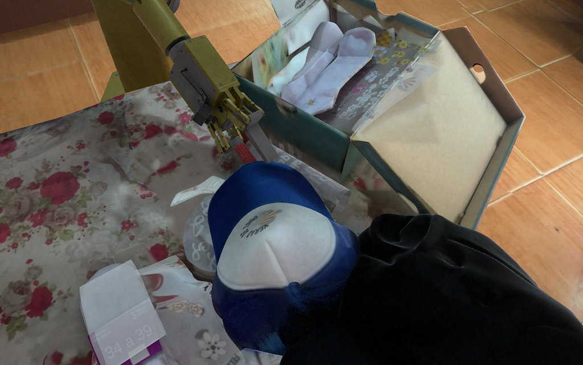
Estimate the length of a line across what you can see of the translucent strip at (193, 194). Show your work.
True size ≈ 9.8 cm
Edge pixels: (170, 206), (223, 179)
Size in the image = √((223 − 170)² + (206 − 179)²) = 59 px
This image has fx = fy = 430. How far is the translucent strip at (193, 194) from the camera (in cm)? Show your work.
Depth = focal length × true size / size in the image = 430 × 9.8 / 59 = 71.4 cm
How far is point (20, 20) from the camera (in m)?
1.99
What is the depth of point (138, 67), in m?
1.10
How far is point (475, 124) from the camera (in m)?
0.80
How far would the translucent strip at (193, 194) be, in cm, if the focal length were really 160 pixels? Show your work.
Depth = focal length × true size / size in the image = 160 × 9.8 / 59 = 26.6 cm
